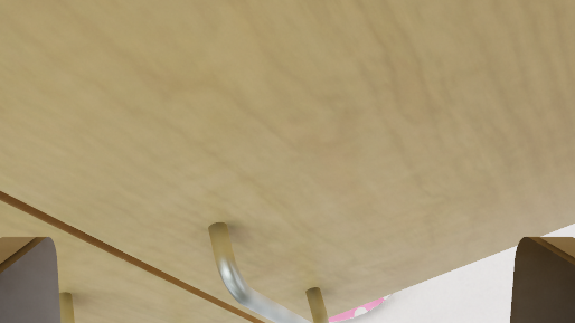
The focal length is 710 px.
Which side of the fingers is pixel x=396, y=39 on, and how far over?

right: 3.8 centimetres

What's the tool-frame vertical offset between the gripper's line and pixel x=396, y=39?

up: 4.4 centimetres

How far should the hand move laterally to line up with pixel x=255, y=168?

left: 0.5 centimetres

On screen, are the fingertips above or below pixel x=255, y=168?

below

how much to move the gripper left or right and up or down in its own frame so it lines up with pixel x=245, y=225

left: 0.9 centimetres and down: 2.8 centimetres

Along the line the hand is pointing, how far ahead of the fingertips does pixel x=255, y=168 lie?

14.7 centimetres

